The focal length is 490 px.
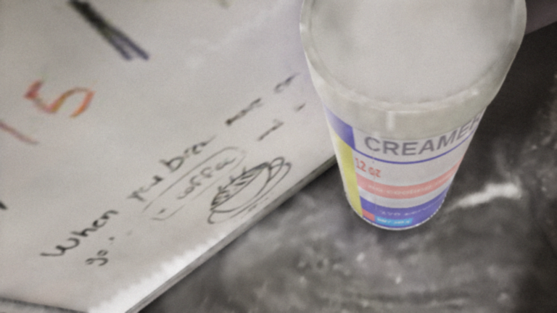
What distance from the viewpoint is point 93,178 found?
0.232 metres

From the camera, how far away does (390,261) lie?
345 millimetres

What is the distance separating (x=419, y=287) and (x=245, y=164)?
0.489 feet

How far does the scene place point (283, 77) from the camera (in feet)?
0.851

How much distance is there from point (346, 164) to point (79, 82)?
137 mm

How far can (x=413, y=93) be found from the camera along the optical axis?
16.3cm

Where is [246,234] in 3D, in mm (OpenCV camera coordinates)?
(-24, 60, 372)

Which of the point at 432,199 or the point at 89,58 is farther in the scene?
the point at 432,199

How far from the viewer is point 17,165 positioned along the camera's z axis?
0.653 ft

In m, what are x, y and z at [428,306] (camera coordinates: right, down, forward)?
(0.102, 0.102, 0.330)

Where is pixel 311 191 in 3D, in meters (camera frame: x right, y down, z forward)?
(0.025, 0.027, 0.373)

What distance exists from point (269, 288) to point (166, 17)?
0.228 metres

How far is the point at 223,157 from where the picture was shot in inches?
11.15

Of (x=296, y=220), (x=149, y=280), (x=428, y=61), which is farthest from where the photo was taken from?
(x=296, y=220)

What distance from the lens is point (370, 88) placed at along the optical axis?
0.548ft

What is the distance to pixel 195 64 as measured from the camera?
215 millimetres

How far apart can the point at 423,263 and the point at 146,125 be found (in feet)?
0.714

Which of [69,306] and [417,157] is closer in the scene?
[417,157]

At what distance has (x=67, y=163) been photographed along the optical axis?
0.214 m

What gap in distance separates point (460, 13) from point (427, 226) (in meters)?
0.208

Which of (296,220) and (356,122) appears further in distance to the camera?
(296,220)

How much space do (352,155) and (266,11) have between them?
0.077 metres

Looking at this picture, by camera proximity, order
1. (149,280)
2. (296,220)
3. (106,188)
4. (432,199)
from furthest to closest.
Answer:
(296,220) → (149,280) → (432,199) → (106,188)
